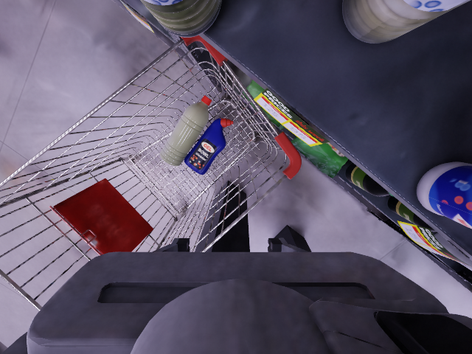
Tell me the distance from the viewpoint to the white bottle seen at column 458, row 195. Roughly is fine.
About 8 inches.
how much sideways and how much vertical for the gripper to target the white bottle seen at column 458, row 195
Roughly is fine.
Right: 9 inches, up: 2 inches.
Align with the price card seen at column 276, row 107: left or right?
Right.
With depth held fixed, what translation aligns the gripper with the spot at pixel column 445, row 149? Roughly is fine.
Right: 10 inches, up: 4 inches.
Advance the TCP 6.8 inches along its approach direction: would it remain short of the price card seen at column 276, row 107? (Y/N)
N.
Report the price card seen at column 276, row 107's offset above or below the gripper's aim line in the end effector's frame. Roughly is fine.
Up: 6 inches.
